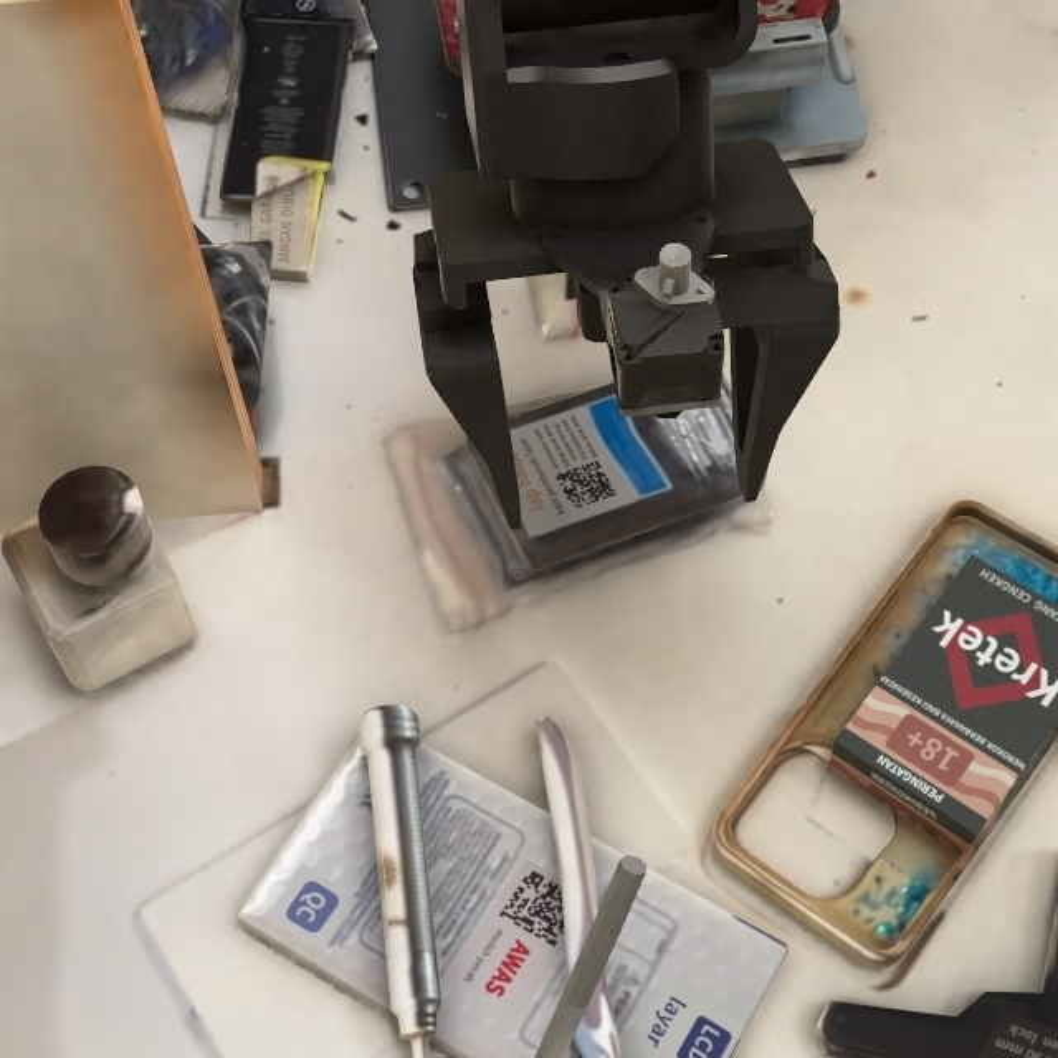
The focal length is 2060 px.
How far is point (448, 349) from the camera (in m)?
0.570
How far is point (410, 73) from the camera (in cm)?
88.6
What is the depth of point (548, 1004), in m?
0.689
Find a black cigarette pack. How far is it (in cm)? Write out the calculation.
Location: (918, 716)
Edge pixels: (891, 810), (1042, 596)
Apparent span = √((1042 − 891)² + (810 − 596)²) = 262 px
Physical span ≈ 9.4 cm
Distance = focal length × physical span ÷ apparent span = 2060 × 9.4 ÷ 262 = 73.9 cm
